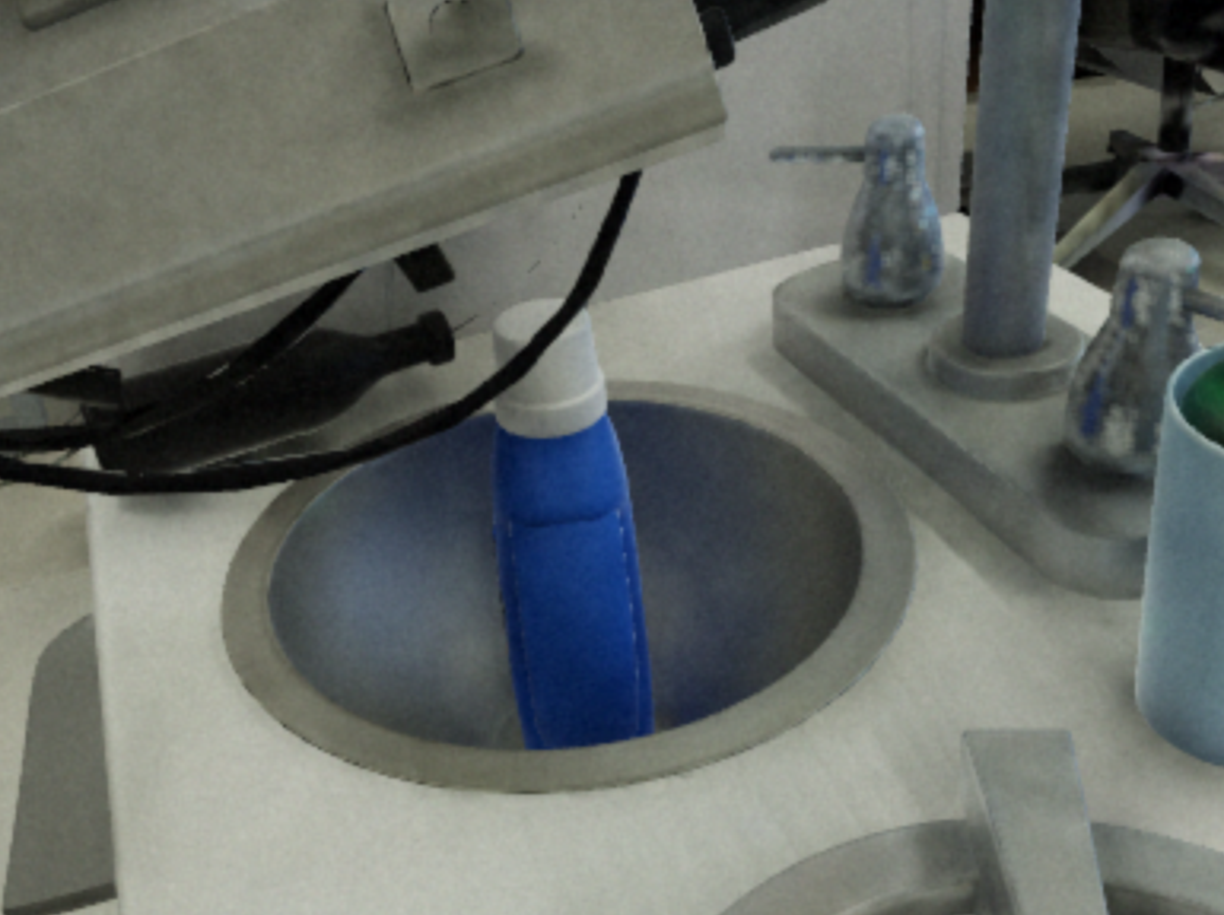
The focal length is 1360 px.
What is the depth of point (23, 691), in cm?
176.6
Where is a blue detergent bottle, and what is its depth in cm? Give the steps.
Location: (551, 646)
Edge pixels: (499, 590), (638, 573)
Span in the image = √((638 - 499)² + (590 - 573)²) = 140 px
Physical span ≈ 3.3 cm
Distance = focal length × physical span / span in the image = 1360 × 3.3 / 140 = 32.1 cm
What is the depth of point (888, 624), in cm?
28.8
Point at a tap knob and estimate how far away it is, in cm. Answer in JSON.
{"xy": [888, 227], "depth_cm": 36.2}
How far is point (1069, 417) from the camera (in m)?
0.298
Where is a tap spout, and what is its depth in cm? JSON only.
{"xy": [1006, 249], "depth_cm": 31.7}
